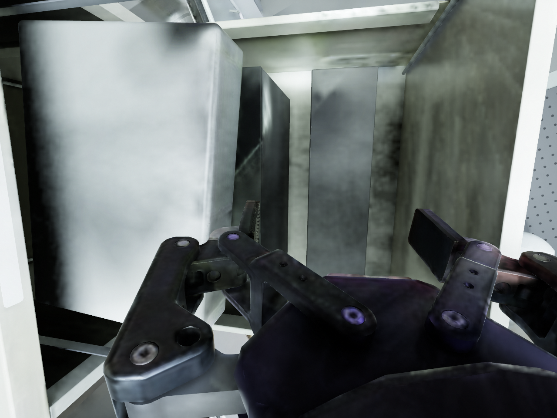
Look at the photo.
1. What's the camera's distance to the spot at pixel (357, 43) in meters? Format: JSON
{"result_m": 0.328}
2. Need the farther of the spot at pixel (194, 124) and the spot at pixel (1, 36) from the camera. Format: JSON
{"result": "spot at pixel (1, 36)"}
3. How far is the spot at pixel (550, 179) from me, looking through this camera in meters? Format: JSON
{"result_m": 0.803}
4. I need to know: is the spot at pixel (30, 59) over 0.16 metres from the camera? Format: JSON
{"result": true}
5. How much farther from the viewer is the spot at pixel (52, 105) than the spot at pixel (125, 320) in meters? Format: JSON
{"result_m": 0.196}
